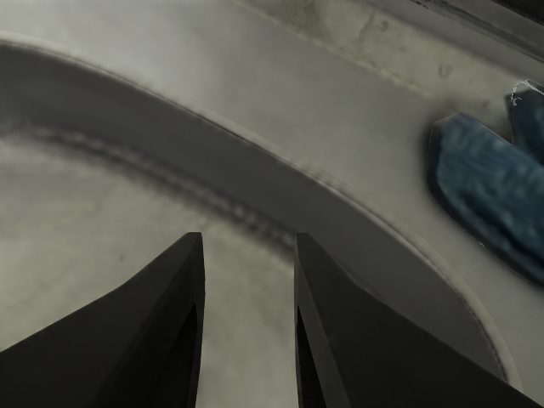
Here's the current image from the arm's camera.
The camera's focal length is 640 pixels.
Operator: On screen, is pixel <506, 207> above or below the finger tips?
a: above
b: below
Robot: a
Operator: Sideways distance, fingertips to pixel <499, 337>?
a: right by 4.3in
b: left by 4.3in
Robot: a
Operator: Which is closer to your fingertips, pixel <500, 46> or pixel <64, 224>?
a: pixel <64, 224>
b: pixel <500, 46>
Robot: b
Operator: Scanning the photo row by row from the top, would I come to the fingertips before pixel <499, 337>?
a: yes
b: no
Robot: a
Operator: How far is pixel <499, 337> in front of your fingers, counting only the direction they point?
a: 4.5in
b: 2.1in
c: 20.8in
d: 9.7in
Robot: a
